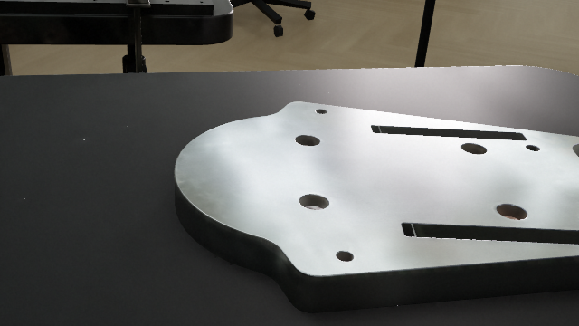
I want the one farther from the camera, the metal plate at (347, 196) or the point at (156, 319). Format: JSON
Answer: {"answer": "metal plate at (347, 196)"}
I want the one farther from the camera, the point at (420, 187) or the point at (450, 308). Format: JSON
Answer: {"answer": "point at (420, 187)"}
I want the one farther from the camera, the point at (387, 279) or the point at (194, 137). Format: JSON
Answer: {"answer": "point at (194, 137)"}
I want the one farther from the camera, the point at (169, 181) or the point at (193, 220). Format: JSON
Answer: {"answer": "point at (169, 181)"}
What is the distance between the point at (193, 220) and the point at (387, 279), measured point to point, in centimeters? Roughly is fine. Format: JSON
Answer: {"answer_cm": 10}
